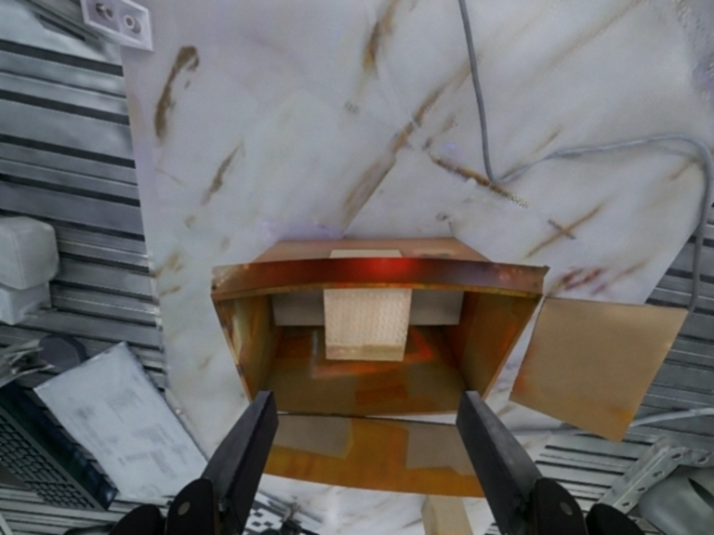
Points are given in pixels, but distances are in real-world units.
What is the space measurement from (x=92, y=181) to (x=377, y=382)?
1.192 ft

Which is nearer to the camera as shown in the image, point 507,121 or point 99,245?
point 507,121

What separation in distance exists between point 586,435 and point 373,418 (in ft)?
1.436

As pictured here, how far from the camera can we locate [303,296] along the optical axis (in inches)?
8.57

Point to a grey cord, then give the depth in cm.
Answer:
(696,264), 25.7 cm

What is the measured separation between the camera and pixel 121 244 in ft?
0.882

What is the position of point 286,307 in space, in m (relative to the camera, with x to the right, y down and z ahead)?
(-0.068, 0.039, 0.222)

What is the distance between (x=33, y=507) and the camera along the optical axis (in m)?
0.461

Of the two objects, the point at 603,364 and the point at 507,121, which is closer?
the point at 603,364

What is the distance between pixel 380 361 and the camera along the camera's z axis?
23.8 cm

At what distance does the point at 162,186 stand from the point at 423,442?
0.354m

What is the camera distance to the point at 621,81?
0.209 metres

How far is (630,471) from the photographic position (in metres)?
0.398

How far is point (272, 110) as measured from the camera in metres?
0.220

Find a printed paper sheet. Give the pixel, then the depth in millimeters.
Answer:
[137, 463], 400 millimeters

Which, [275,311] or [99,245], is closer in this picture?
[275,311]

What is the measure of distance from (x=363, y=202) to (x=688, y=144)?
0.325m

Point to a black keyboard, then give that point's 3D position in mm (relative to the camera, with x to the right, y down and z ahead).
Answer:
[35,434], at (-495, 257, 353)

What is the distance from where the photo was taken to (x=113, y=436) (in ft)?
1.239

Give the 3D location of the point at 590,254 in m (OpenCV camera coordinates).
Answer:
(0.271, -0.016, 0.266)
